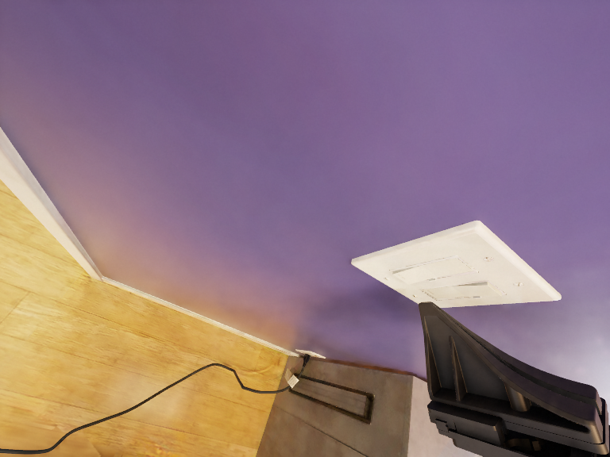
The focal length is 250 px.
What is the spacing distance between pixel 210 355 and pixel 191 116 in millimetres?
1206

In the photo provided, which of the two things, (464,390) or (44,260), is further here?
(44,260)

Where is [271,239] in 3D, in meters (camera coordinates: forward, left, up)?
(0.280, 0.038, -0.012)

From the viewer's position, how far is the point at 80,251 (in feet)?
2.02

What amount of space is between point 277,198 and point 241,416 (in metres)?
1.27

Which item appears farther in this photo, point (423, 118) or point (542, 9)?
point (423, 118)

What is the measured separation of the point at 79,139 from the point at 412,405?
874 mm

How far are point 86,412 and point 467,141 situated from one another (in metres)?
1.32

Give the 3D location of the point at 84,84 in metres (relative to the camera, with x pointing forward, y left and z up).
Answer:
(0.169, 0.149, 0.097)

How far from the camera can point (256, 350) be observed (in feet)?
4.04

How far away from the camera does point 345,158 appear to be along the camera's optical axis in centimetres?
15.6

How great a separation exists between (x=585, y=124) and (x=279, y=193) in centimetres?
17.3

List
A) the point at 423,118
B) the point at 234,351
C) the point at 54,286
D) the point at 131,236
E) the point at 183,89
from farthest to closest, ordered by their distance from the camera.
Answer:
the point at 234,351
the point at 54,286
the point at 131,236
the point at 183,89
the point at 423,118

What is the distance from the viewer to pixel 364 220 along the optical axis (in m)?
0.20

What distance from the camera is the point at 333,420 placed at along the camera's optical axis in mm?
857

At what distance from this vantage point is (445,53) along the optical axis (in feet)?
0.33

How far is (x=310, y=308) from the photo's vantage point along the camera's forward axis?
472 millimetres

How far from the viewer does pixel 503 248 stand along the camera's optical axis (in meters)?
0.18

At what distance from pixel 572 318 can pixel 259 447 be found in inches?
51.87

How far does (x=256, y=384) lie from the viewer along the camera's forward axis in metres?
1.18

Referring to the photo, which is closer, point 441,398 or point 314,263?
point 441,398

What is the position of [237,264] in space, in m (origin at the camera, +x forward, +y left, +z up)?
(0.384, 0.103, -0.056)

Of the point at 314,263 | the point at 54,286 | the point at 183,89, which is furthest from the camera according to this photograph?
the point at 54,286
